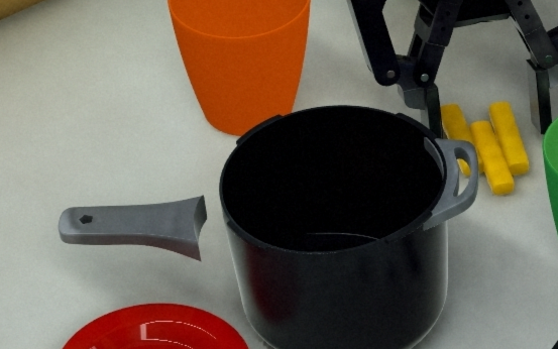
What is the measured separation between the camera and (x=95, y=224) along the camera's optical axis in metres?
1.25

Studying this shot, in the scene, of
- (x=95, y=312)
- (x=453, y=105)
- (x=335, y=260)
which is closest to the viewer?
(x=335, y=260)

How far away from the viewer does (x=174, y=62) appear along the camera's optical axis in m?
1.44

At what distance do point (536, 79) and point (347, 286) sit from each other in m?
0.21

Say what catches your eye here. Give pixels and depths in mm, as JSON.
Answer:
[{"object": "yellow toy chip", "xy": [489, 150], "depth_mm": 1352}, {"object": "black container", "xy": [376, 288], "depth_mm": 1203}, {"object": "orange cup", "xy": [247, 80], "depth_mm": 1346}]

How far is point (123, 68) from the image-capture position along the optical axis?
144.0 centimetres

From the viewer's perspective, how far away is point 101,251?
132.0 cm

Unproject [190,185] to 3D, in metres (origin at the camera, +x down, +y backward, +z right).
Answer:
(0.006, -1.357, -0.048)

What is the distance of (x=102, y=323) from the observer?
1259mm

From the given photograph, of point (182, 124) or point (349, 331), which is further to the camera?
point (182, 124)

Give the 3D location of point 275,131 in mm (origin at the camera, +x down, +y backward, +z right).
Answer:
(-22, -1269, -2)

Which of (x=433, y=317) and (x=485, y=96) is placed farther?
(x=485, y=96)

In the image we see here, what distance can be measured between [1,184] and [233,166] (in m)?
0.17

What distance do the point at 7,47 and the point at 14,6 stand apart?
32 millimetres

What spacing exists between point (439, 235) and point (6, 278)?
0.784ft

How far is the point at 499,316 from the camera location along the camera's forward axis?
4.158 feet

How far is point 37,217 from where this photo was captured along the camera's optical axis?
1.34 m

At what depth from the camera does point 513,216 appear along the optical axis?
1325 mm
